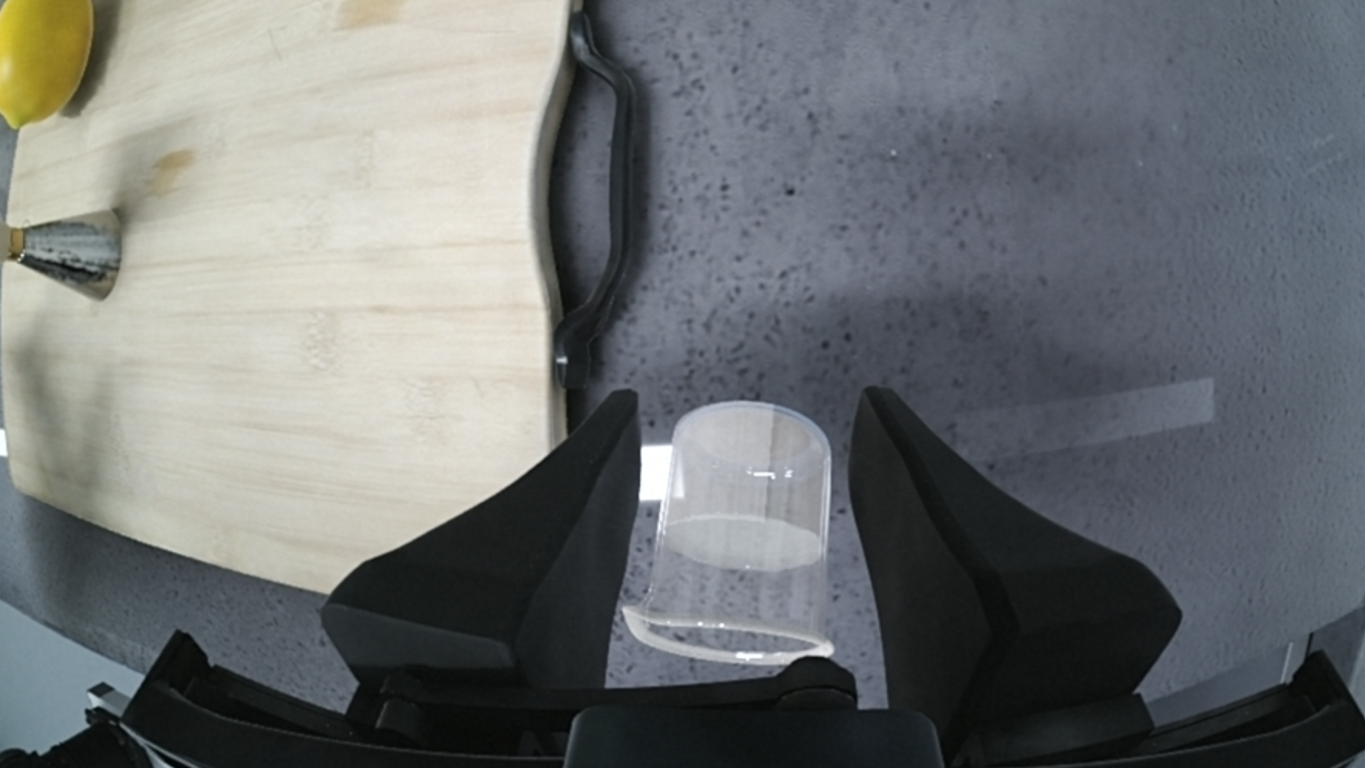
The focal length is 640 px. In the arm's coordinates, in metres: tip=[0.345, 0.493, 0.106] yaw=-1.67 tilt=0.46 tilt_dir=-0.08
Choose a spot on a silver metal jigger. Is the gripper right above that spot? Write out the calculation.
Silver metal jigger: at (84, 266)
Where the gripper would land: (752, 404)
Gap right in the image ~ -0.279 m
Gap up in the image ~ 0.036 m
Image right, in the arm's axes = (cos(yaw), sin(yaw)) = (cos(-1.67), sin(-1.67)) = (-0.099, -0.995)
Image up, in the arm's axes = (-sin(yaw), cos(yaw)) = (0.995, -0.099)
Move = gap right * image right + gap up * image up = -0.279 * (-0.099, -0.995) + 0.036 * (0.995, -0.099) = (0.063, 0.274) m
Goal = tip + move = (0.345, 0.493) + (0.063, 0.274) = (0.408, 0.767) m
Length of the move = sqrt(0.063**2 + 0.274**2) = 0.281 m
Lined up (within 0.02 m)? 0.281 >= 0.02, so no
